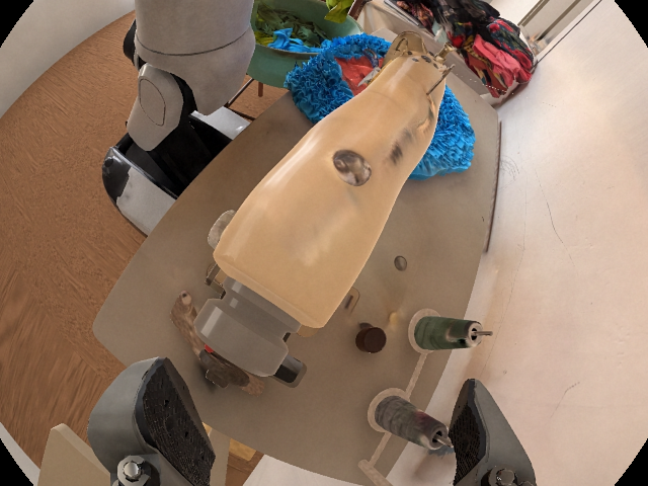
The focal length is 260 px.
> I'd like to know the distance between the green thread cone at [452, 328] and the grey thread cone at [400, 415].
136 millimeters
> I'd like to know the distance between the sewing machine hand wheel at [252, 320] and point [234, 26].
448 millimeters
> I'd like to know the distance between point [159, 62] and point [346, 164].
414 millimeters
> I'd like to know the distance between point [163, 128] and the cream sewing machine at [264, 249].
552 millimeters
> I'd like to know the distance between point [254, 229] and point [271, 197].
24 millimeters
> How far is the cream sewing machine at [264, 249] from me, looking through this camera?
155 millimeters
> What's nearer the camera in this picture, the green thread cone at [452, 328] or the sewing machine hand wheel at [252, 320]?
The sewing machine hand wheel
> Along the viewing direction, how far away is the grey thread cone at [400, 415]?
279 millimeters
